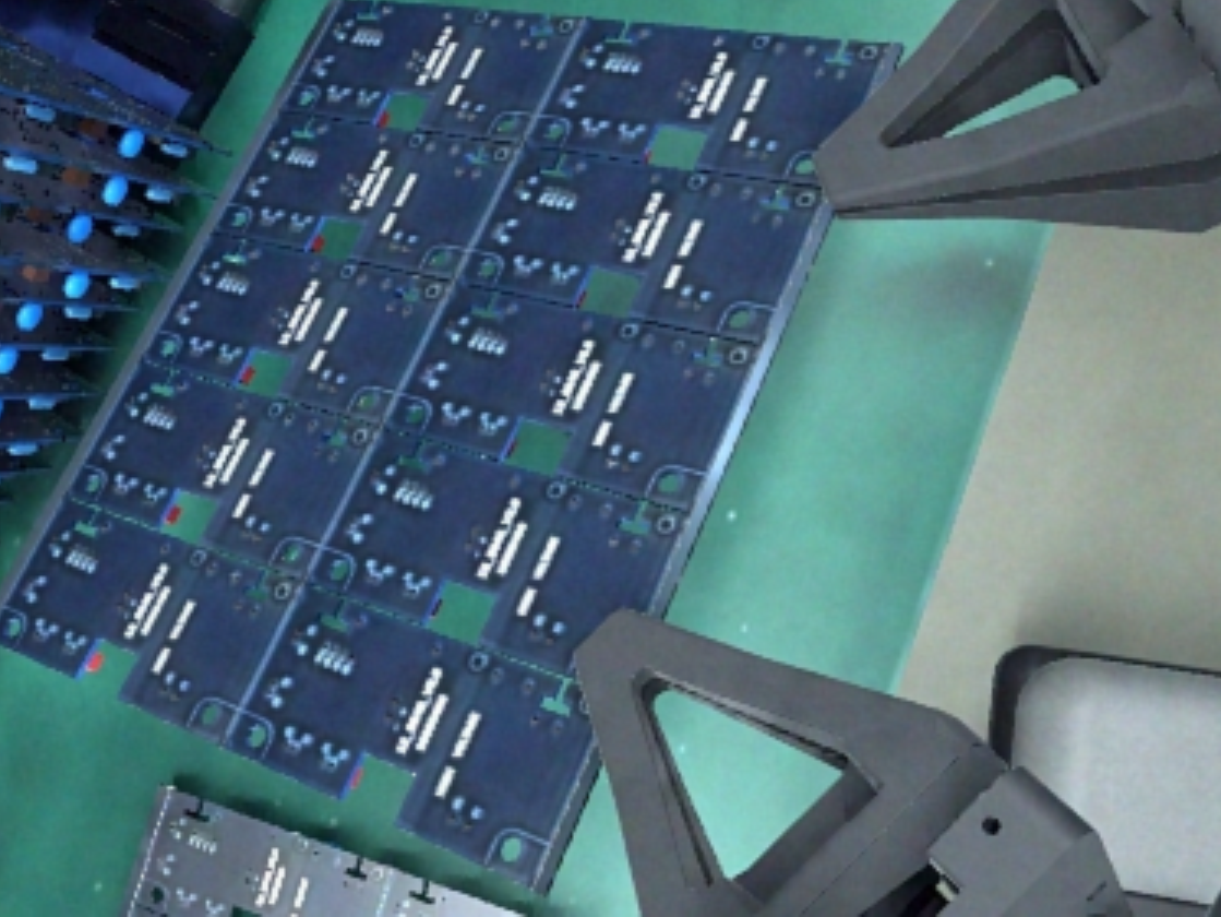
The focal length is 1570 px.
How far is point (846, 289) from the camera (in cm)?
52.7
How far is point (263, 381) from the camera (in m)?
0.56
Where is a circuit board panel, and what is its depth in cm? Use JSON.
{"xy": [502, 794], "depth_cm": 30.7}
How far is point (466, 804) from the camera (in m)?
0.31
